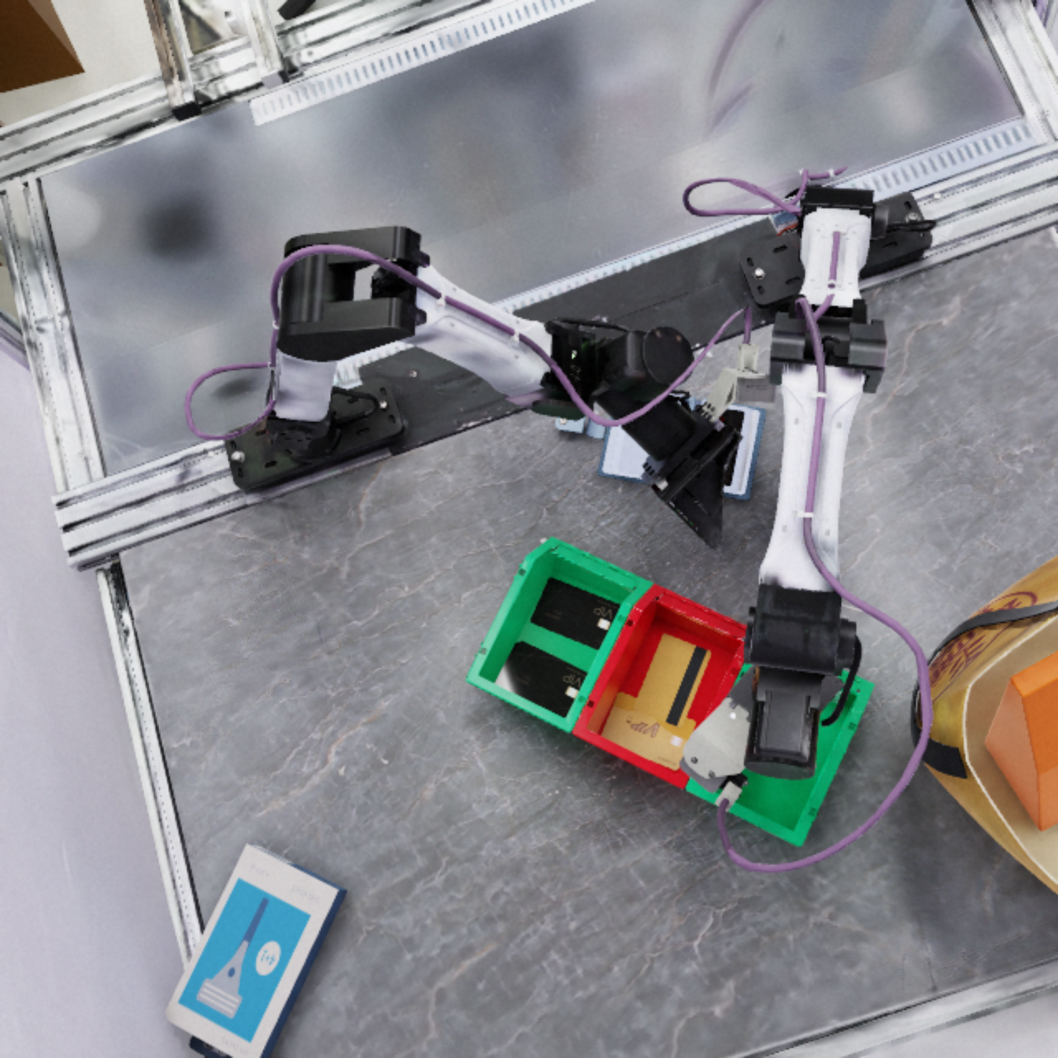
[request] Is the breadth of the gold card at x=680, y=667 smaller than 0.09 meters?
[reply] Yep
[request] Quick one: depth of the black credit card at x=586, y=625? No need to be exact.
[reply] Approximately 1.4 meters
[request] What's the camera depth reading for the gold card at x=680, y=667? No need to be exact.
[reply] Approximately 1.4 meters
